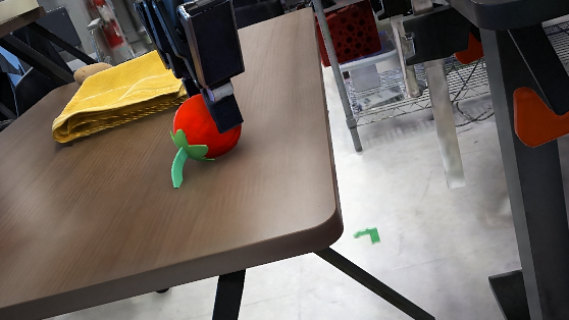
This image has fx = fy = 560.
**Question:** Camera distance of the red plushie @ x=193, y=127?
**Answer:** About 16.2 inches

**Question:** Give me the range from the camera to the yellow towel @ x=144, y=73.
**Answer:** About 27.3 inches

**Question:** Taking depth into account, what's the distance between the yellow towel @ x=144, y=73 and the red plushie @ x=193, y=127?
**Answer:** About 12.4 inches

